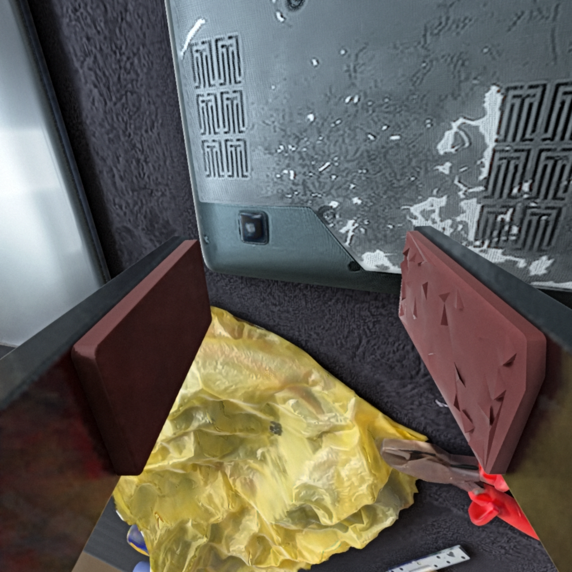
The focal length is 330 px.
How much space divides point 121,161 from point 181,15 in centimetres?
9.2

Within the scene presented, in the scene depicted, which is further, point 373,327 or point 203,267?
point 373,327

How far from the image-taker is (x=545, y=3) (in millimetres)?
95

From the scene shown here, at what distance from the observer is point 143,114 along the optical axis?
182mm

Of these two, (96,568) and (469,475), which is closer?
(469,475)

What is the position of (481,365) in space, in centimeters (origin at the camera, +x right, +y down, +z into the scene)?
(2.5, 1.0, 4.3)

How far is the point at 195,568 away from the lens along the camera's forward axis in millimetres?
273

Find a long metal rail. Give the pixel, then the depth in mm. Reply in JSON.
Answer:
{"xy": [450, 557], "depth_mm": 231}

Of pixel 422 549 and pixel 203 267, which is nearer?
pixel 203 267

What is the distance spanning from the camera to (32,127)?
195 millimetres

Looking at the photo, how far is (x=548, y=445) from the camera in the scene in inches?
1.37

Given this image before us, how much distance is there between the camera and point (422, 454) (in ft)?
0.647

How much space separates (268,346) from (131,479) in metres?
0.171

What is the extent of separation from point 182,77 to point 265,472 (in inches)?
10.42

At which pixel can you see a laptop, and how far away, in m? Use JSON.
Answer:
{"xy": [287, 241], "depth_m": 0.157}

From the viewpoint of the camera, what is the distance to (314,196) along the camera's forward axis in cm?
14.3

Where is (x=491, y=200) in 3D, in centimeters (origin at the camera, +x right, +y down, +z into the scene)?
(7.3, -3.0, 11.9)

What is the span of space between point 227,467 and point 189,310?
25.8 cm

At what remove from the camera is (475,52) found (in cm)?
10.5
